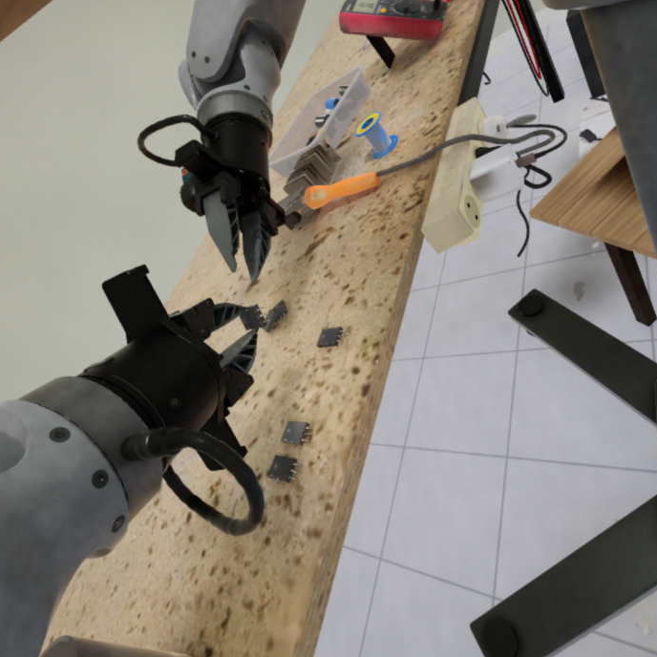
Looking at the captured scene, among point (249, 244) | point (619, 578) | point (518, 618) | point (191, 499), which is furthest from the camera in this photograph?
point (518, 618)

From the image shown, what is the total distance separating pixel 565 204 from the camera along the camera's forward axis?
715mm

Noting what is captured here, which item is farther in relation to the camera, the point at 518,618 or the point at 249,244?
the point at 518,618

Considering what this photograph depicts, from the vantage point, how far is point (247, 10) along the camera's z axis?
400 mm

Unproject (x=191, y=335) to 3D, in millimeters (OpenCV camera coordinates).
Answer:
(-83, 4, 246)

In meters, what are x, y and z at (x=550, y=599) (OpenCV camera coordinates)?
(0.362, 0.441, 0.676)

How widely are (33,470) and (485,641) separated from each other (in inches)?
32.03

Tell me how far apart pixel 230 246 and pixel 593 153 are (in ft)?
2.355

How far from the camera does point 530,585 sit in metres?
0.703

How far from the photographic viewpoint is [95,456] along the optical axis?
16.2cm

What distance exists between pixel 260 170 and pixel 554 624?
0.797 meters

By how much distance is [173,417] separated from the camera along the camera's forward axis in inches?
8.22

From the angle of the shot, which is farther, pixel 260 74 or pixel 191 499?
pixel 260 74

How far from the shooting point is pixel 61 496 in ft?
0.480

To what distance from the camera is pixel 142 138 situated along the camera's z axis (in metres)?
0.410

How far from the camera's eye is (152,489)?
193 millimetres

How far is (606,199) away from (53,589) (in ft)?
2.680
